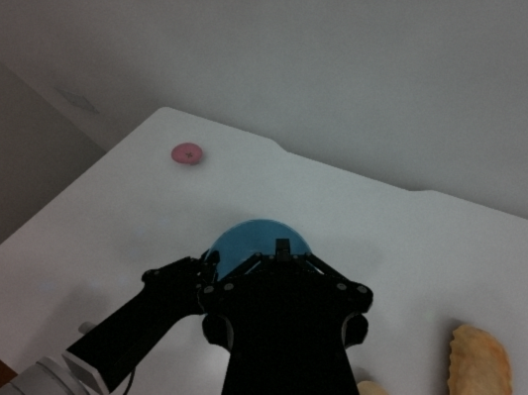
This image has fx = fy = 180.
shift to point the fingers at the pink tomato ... 8.4 in left, 2.4 in up.
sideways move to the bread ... 11.4 in right.
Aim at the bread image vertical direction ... Down.
